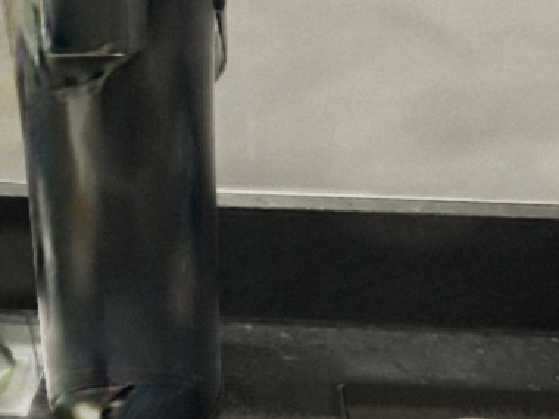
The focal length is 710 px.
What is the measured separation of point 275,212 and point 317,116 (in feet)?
0.23

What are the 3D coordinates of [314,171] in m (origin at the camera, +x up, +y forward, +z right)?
(0.026, 0.504, 0.024)

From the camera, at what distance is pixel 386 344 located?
52.0 cm

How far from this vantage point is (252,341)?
1.681 feet

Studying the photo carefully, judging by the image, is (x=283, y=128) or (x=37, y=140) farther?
(x=283, y=128)

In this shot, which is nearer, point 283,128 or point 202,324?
point 202,324

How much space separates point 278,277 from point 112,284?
0.18m

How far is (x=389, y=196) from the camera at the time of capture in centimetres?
51.5

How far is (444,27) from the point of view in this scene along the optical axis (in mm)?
460

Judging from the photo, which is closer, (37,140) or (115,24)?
(115,24)

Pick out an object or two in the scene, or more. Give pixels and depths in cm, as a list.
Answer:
- black thermos flask (111, 294): 36.6 cm

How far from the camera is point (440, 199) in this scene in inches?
20.29

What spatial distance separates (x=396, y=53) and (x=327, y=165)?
0.09 m

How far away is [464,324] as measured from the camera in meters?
0.54

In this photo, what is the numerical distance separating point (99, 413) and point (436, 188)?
0.28 meters

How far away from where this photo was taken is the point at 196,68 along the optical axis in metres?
0.34

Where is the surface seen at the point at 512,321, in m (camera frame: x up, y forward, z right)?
(-0.084, 0.541, 0.172)

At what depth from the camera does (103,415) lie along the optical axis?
401 mm
